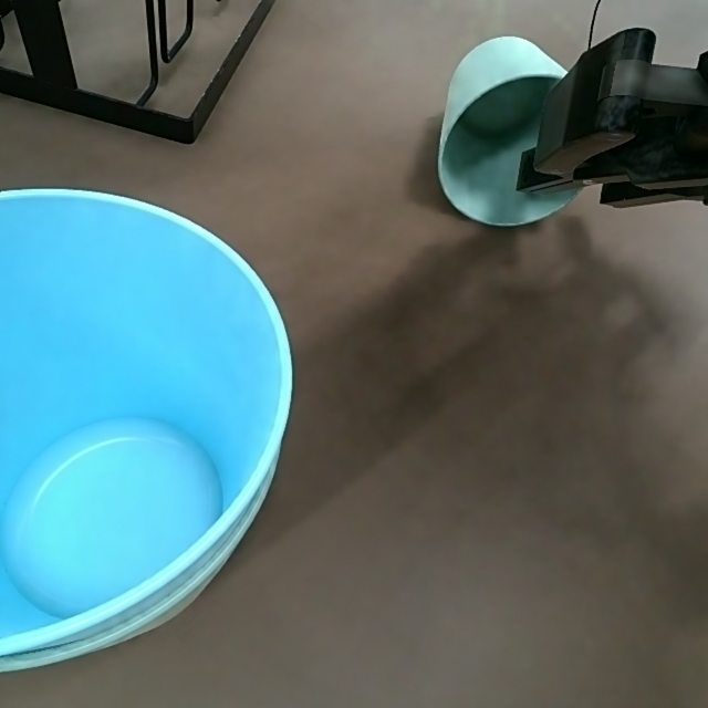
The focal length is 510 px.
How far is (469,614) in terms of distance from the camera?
0.17m

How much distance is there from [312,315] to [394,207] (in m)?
0.09

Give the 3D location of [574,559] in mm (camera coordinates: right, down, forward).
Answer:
(79, 73, 184)

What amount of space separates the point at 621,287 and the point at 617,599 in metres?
0.16

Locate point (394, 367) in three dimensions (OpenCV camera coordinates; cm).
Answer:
(1.7, 0.6, 21.4)

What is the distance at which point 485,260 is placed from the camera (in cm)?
26.1

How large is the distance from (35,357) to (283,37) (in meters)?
0.30

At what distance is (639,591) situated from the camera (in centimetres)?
18.2

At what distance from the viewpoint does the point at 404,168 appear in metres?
0.29

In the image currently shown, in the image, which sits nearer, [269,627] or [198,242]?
[198,242]

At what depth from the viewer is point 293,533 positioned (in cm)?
16.9

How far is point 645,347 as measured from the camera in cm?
25.0

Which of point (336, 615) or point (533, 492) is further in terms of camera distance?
point (533, 492)

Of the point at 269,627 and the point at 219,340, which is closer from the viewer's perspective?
the point at 219,340

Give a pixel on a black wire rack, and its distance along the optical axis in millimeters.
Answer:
(51, 38), 227 millimeters

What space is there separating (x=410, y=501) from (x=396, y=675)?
53 millimetres

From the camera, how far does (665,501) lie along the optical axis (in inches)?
8.06

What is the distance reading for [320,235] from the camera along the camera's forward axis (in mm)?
245
